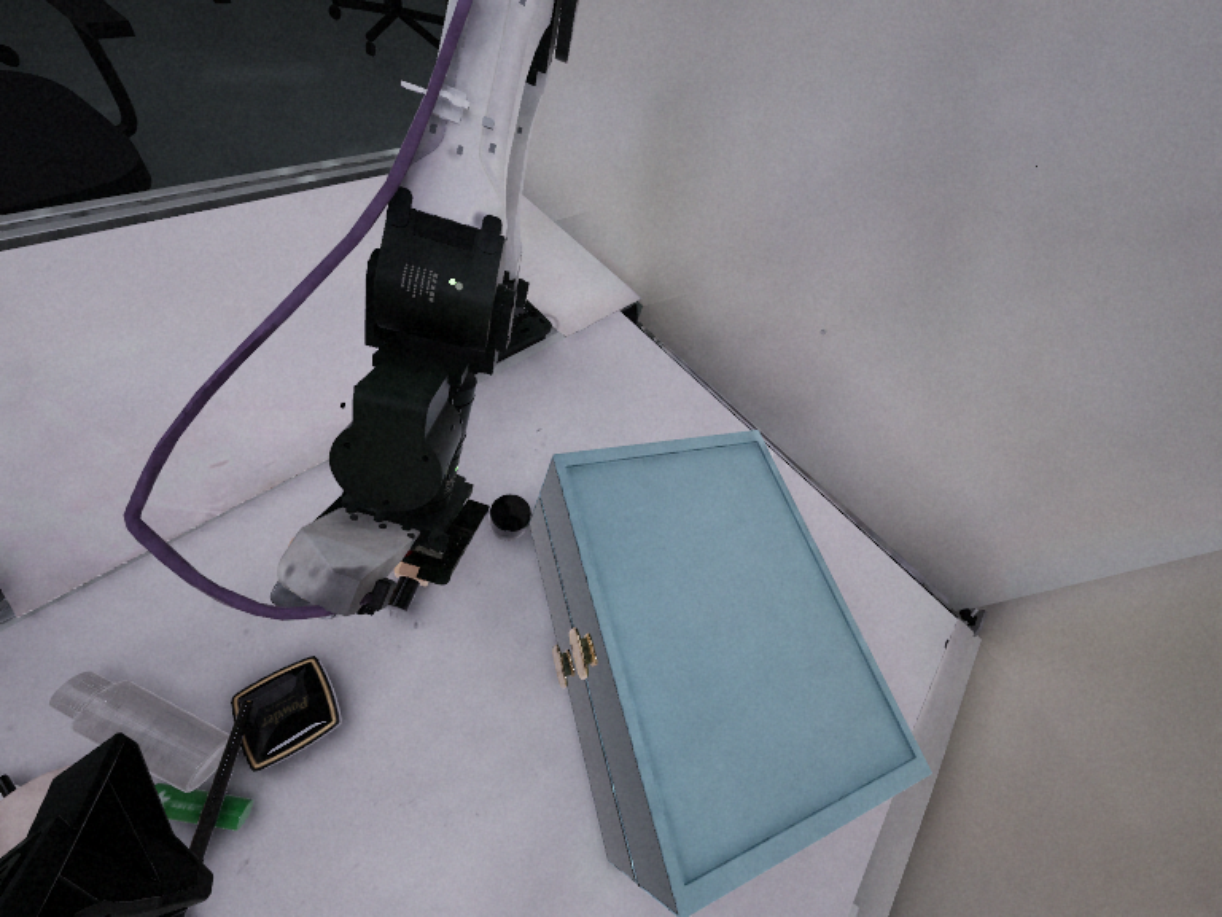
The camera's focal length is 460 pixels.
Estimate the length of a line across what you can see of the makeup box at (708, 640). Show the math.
True size ~ 27.3 cm
Opposite edges: (572, 710), (832, 577)
Apparent size = sqrt((832 - 572)**2 + (710 - 577)**2) = 292 px
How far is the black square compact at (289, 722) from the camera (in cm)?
38.1
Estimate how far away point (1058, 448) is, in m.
0.53
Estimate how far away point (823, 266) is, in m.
0.58
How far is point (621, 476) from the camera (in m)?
0.43
